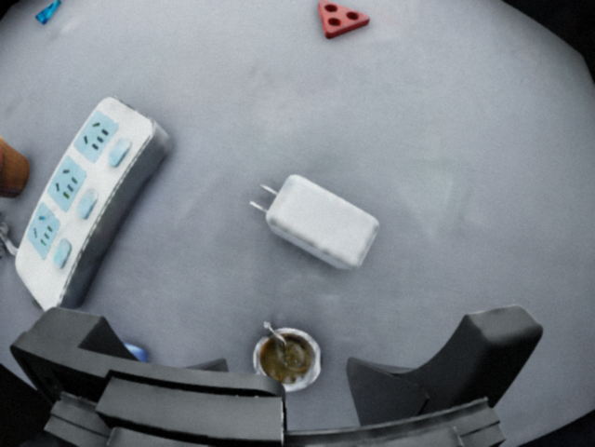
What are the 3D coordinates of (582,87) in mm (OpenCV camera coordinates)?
(448, -214, 236)

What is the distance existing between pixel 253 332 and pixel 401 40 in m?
0.287

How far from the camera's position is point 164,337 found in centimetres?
17.6

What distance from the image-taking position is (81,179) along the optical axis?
15.7 centimetres

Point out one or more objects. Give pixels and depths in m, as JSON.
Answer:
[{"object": "charger", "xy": [348, 230], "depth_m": 0.136}, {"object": "red triangle block", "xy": [330, 18], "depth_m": 0.210}, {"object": "power strip", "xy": [84, 214], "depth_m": 0.151}]

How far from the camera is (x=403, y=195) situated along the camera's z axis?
0.644ft

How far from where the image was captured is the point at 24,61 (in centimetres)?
21.2

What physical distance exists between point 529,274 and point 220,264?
0.264 m

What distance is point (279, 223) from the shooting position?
0.136 metres

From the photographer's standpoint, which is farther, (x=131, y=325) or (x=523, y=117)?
(x=523, y=117)

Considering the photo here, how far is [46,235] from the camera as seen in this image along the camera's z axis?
0.151 metres

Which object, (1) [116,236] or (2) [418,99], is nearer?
(1) [116,236]

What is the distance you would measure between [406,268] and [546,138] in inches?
9.25

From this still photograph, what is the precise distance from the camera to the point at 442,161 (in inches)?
7.93

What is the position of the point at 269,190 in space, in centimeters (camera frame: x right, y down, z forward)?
(-1.8, -2.0, 17.2)

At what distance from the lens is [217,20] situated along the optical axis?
21.7cm

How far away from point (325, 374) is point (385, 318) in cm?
5.8
